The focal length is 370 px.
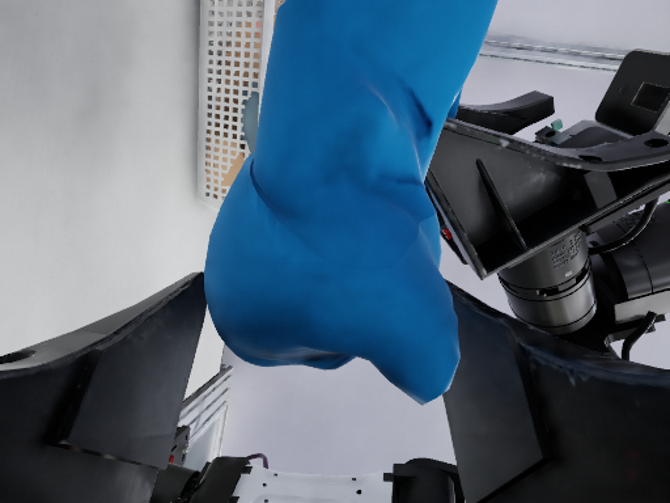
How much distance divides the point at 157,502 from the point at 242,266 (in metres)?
0.540

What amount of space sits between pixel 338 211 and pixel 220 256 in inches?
1.17

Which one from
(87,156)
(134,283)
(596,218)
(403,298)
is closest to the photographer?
(403,298)

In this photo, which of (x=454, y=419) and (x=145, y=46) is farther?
(x=145, y=46)

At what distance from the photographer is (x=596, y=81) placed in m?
0.683

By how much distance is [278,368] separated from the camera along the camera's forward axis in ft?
2.624

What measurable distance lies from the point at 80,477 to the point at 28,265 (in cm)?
29.5

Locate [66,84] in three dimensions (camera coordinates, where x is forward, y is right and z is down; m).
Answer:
(0.295, -0.217, -0.135)

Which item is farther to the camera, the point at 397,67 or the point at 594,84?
the point at 594,84

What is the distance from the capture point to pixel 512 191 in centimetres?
17.0

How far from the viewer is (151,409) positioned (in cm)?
10.0

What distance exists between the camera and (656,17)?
56.2cm

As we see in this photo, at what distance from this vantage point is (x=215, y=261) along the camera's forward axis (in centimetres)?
9.0

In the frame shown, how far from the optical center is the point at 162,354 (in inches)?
4.16

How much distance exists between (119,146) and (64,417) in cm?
36.4

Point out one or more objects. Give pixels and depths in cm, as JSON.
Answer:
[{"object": "white laundry basket", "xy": [262, 8], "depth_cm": 40.6}]

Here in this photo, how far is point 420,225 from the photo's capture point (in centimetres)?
9.4

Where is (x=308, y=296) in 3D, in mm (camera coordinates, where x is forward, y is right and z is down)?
(61, -4, 8)
